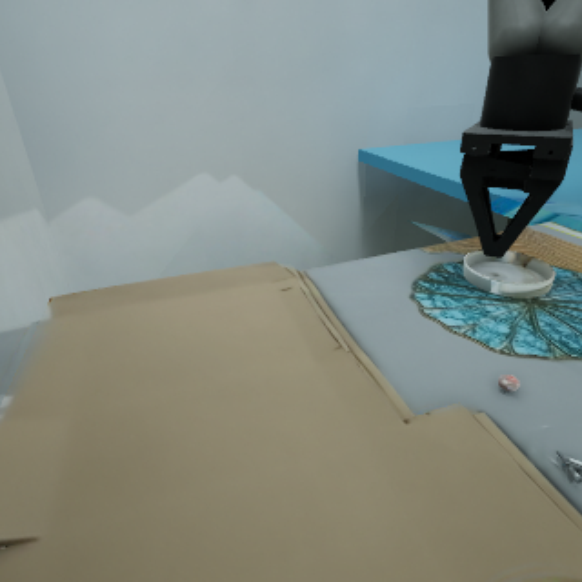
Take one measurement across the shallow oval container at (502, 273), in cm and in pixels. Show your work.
Actual span: about 7.3 cm
Endpoints: (463, 271), (554, 276)
Apparent span = sqrt((554 - 463)^2 + (276 - 271)^2) = 91 px
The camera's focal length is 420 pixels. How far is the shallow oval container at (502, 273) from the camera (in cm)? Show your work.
Depth = focal length * actual span / apparent span = 420 * 7.3 / 91 = 33.7 cm
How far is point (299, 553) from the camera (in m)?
0.154
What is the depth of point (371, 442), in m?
0.199
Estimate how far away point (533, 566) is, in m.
0.149
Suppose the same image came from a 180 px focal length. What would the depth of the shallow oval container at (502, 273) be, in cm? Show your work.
Depth = focal length * actual span / apparent span = 180 * 7.3 / 91 = 14.4 cm
